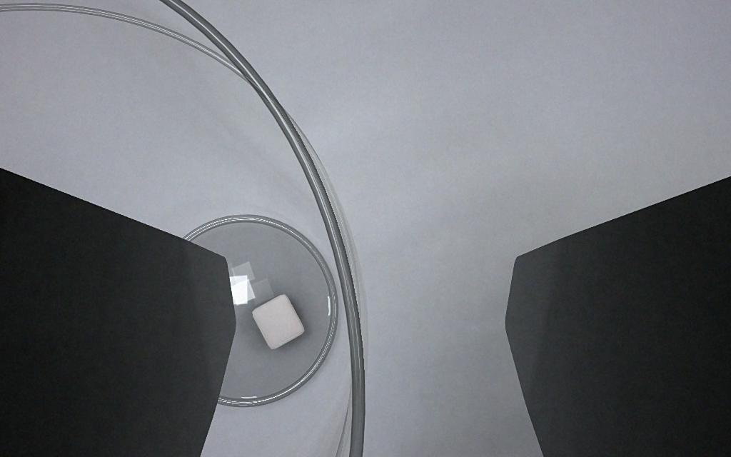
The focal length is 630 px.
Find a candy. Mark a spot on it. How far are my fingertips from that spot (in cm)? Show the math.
Where the fingertips would meet: at (370, 288), depth ≈ 8.1 cm
Candy: at (278, 315), depth ≈ 20.2 cm
Ahead = object depth - fingertip depth = 20.2 - 8.1 = 12.1 cm
Right of the fingertips ≈ -2.9 cm
Down from the fingertips ≈ 2.0 cm
Straight-line distance = sqrt(ahead^2 + right^2 + down^2) = sqrt(12.1^2 + (-2.9)^2 + 2.0^2) = 12.6 cm
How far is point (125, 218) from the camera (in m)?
0.047
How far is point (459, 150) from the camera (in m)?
0.216
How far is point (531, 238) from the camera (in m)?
0.212
